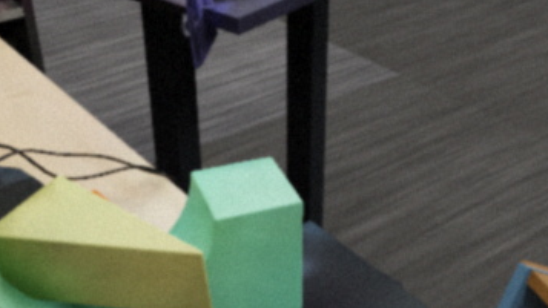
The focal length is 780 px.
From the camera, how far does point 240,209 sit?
0.289m

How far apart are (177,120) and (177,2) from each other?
387 mm

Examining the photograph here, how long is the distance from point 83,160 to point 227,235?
1.015ft

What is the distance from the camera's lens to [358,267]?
1.243ft

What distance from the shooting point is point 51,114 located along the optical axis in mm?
635

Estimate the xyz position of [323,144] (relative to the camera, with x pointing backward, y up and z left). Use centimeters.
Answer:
(-185.9, 2.2, -11.7)

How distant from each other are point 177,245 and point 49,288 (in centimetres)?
5.8

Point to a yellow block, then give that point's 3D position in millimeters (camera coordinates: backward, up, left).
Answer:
(77, 250), at (-268, -34, 68)

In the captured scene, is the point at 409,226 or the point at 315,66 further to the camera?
the point at 409,226

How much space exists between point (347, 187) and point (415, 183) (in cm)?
20.6

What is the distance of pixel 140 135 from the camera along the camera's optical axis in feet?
8.779

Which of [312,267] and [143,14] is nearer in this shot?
[312,267]

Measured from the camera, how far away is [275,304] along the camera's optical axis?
31.5 cm

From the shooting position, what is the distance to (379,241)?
2129 mm

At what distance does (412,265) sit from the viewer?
203.7cm

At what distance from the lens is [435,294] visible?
1.938 meters

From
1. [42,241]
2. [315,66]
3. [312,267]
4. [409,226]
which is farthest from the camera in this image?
[409,226]

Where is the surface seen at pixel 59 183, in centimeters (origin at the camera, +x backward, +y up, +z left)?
(-28.9, -1.1, 8.1)
